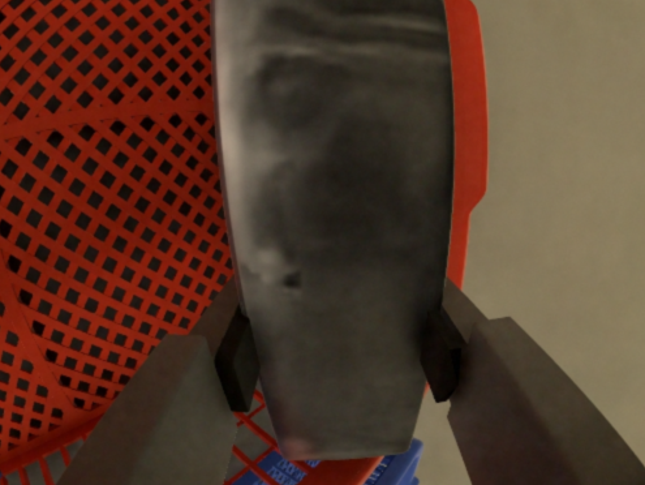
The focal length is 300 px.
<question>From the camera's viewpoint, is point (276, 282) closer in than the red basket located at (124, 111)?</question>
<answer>yes</answer>
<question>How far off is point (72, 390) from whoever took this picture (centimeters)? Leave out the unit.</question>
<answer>7.7</answer>
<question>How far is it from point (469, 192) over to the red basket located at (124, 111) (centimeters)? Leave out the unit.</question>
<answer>14.1</answer>
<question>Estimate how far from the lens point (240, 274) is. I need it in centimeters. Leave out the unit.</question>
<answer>4.7</answer>
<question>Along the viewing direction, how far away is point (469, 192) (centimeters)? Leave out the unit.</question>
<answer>11.7</answer>
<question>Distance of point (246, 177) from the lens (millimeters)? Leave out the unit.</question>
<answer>42</answer>
